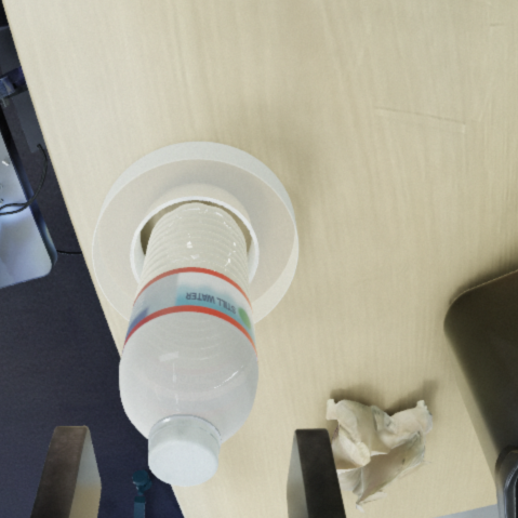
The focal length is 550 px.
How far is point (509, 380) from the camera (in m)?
0.293
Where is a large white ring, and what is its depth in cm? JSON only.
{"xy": [189, 160], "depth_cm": 30.1}
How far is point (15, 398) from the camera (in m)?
1.551
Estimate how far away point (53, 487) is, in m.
0.099
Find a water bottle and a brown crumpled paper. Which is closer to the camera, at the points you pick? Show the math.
Water bottle: pixel (183, 360), depth ~ 21.9 cm
Brown crumpled paper: pixel (359, 446), depth ~ 40.7 cm
Comparison: 21.9 < 40.7
Closer: water bottle
